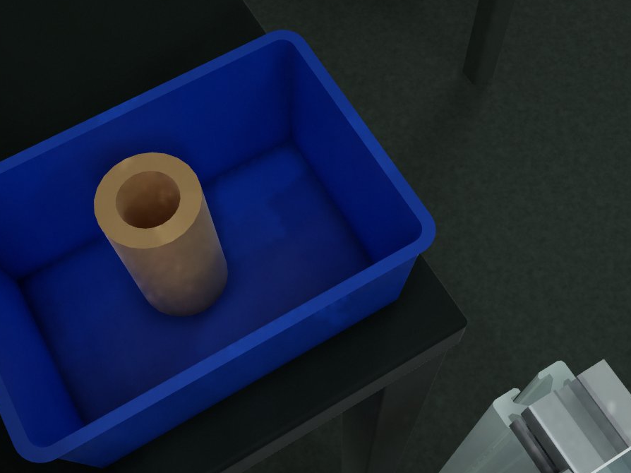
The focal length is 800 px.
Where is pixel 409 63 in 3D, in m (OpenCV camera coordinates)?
(0.153, -0.284, 1.315)

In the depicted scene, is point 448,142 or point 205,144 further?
point 448,142

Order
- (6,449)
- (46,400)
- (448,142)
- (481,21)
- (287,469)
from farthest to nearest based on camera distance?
(448,142) → (481,21) → (287,469) → (6,449) → (46,400)

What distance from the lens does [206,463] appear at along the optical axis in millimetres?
334

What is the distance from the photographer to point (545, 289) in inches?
45.07

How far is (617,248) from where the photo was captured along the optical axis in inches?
45.99

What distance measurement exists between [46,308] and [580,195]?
39.26 inches

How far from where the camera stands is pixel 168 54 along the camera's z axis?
0.42 metres

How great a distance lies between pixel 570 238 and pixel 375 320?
35.09 inches

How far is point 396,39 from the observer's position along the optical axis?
133.6cm

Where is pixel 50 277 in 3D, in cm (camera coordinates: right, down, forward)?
(-12.1, 1.9, 36.7)

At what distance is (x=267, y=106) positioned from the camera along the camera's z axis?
36.5 centimetres

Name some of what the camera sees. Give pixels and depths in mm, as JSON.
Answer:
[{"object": "tan hollow cylinder", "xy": [147, 231], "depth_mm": 292}]

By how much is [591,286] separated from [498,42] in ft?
1.28

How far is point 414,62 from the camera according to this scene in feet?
4.32

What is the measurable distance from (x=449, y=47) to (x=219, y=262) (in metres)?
1.07

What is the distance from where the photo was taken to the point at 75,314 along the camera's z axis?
359 millimetres

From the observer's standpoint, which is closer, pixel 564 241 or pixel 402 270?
pixel 402 270
